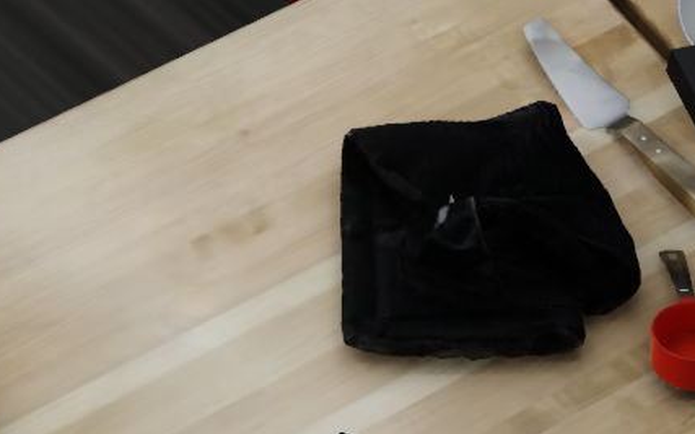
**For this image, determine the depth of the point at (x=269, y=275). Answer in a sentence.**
The camera's distance to the point at (x=269, y=275) comes out to 2.31 metres.

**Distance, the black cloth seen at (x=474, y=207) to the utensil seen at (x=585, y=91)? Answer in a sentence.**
The actual distance between the black cloth seen at (x=474, y=207) and the utensil seen at (x=585, y=91) is close to 0.26 metres.

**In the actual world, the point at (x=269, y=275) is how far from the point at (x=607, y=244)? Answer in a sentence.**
A string stretched from the point at (x=269, y=275) to the point at (x=607, y=244) would measure 0.28 metres.

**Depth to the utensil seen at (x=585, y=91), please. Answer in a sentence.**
The utensil seen at (x=585, y=91) lies at roughly 2.42 metres from the camera.

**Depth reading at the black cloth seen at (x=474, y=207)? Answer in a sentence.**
In camera coordinates, the black cloth seen at (x=474, y=207) has a depth of 2.21 metres.

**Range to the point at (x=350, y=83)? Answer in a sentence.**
As far as I can tell, the point at (x=350, y=83) is 2.43 metres from the camera.

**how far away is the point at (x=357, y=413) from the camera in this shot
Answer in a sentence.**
The estimated depth of the point at (x=357, y=413) from the camera is 2.22 metres.

